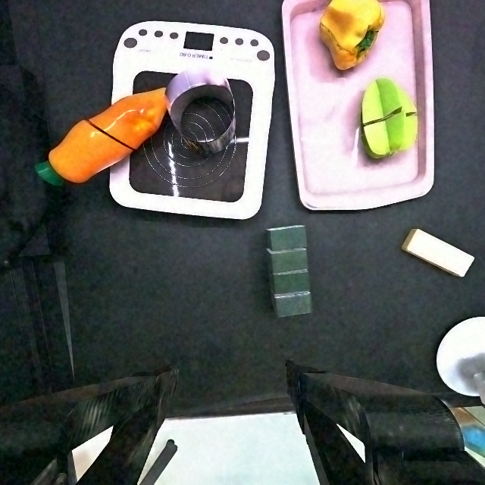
[INFO] tool-frame up/down offset to the point at (161, 286): 0.026 m up.
[INFO] the yellow block at (449, 260) approach depth from the gripper tips: 0.127 m.
[INFO] Hand cam up/down from the gripper axis for the orange toy vegetable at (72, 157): Up.
